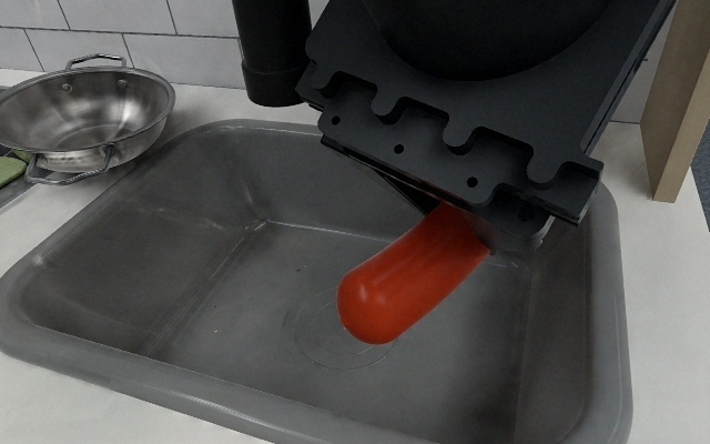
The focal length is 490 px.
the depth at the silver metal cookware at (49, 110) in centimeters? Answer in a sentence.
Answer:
The silver metal cookware at (49, 110) lies at roughly 30 centimetres from the camera.
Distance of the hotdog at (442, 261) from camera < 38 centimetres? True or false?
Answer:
true
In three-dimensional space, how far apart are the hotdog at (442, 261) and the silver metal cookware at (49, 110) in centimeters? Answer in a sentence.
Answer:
Going straight from the hotdog at (442, 261) to the silver metal cookware at (49, 110) covers 27 centimetres.
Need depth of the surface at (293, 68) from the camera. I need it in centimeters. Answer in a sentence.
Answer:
The surface at (293, 68) sits 16 centimetres from the camera.
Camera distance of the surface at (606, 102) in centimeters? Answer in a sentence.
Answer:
In this image, the depth of the surface at (606, 102) is roughly 10 centimetres.
